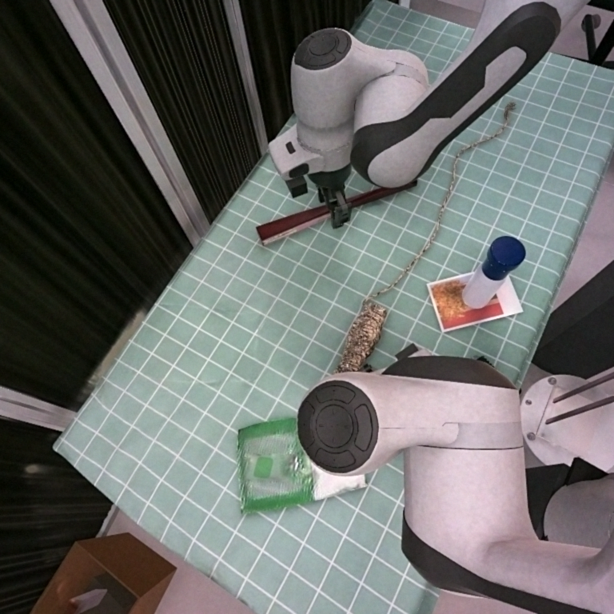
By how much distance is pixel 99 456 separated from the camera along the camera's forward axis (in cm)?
74.0

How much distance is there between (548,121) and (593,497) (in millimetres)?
713

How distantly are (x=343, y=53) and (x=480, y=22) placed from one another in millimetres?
159

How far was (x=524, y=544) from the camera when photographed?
1.022 ft

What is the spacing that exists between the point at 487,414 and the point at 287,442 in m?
0.435

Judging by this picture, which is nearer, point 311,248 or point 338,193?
point 338,193

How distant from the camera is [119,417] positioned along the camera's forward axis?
2.497ft

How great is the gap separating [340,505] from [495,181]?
652 millimetres

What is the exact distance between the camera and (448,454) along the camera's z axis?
13.80 inches

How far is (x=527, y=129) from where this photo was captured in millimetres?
935

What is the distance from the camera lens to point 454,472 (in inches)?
13.64

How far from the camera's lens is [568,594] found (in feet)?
0.822

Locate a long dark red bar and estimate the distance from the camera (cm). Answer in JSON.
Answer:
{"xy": [286, 225], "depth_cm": 85.4}

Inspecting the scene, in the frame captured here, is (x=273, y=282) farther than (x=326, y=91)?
Yes

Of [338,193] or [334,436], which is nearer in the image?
[334,436]

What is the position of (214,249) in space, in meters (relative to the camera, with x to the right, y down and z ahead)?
(-0.173, -0.108, 0.873)

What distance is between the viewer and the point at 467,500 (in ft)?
1.117

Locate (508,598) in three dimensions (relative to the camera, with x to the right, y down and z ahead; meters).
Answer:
(0.126, 0.182, 0.292)
